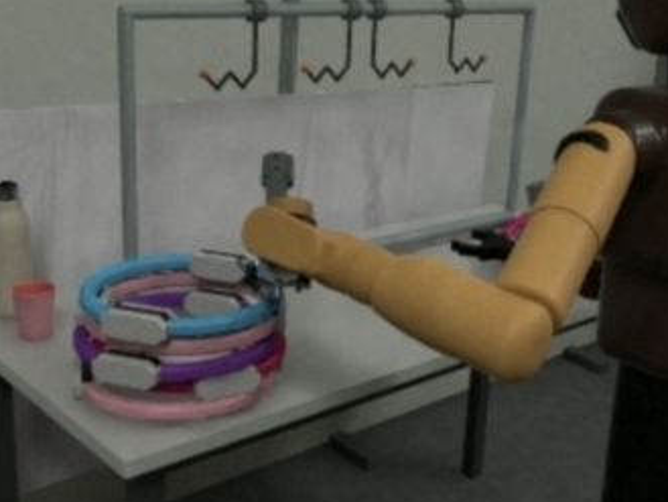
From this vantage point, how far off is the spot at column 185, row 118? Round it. Around 2.0 metres.
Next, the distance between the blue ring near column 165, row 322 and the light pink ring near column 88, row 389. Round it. Around 0.2 metres.
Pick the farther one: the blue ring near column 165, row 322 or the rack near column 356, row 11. The rack.
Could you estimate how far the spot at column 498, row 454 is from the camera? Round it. Around 2.8 metres.
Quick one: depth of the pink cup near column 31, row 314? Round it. Around 1.6 metres.
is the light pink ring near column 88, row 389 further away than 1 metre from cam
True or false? True.
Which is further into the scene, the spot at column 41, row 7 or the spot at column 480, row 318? The spot at column 41, row 7.
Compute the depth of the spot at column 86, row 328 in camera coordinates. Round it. Around 1.4 metres.
